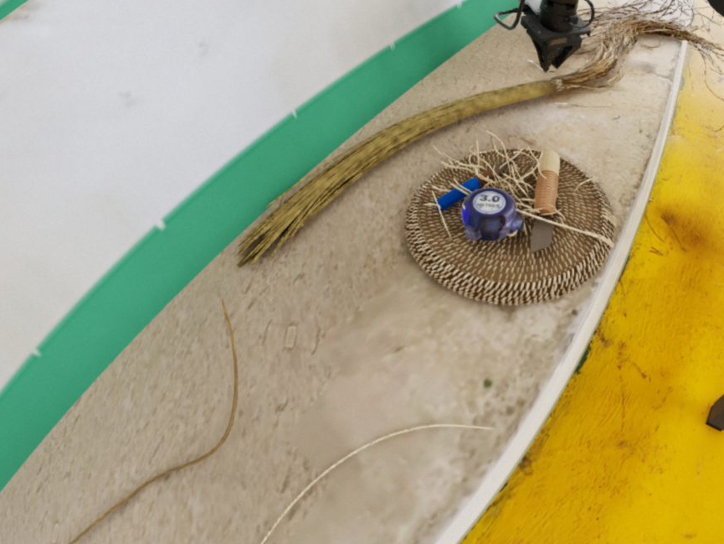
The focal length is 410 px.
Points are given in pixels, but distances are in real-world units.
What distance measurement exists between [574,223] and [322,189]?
0.317 m

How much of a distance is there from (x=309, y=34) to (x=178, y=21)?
19.2 centimetres

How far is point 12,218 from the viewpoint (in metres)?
0.314

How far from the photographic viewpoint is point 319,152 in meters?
0.603

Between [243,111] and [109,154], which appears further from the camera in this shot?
[243,111]

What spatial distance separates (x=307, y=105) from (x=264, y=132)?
7.9 centimetres

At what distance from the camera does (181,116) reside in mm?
420

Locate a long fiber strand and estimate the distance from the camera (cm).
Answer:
(234, 399), 31.9 cm

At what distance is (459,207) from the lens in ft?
1.480

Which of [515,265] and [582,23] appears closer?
[515,265]

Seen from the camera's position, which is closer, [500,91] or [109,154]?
[109,154]

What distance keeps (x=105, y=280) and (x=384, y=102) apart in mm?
513

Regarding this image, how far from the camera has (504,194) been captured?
1.315ft

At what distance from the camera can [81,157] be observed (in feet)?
1.154

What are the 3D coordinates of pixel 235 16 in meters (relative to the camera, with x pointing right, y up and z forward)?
(-0.150, 0.302, 0.409)

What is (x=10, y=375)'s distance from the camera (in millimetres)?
359

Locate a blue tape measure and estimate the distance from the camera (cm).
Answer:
(498, 211), 38.9 cm

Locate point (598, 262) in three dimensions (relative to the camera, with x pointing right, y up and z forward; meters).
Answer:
(0.239, 0.008, 0.371)

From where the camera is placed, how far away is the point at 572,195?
1.373 ft
